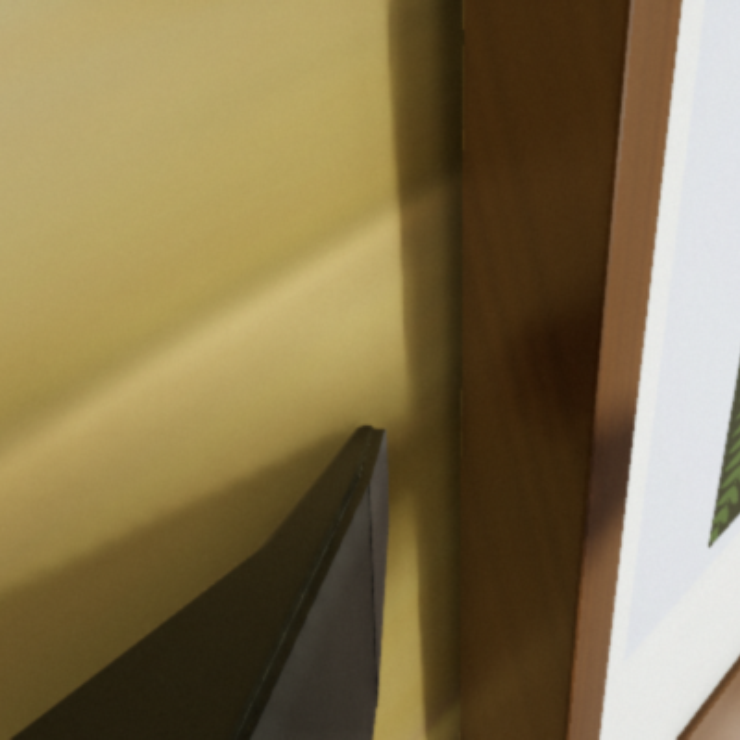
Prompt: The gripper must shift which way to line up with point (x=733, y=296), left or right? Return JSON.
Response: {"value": "right"}

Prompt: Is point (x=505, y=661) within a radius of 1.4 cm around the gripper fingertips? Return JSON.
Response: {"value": false}

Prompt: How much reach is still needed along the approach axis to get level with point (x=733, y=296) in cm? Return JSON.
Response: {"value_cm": 6.7}

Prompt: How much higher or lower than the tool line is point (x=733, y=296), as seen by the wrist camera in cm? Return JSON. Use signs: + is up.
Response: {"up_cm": 1.0}

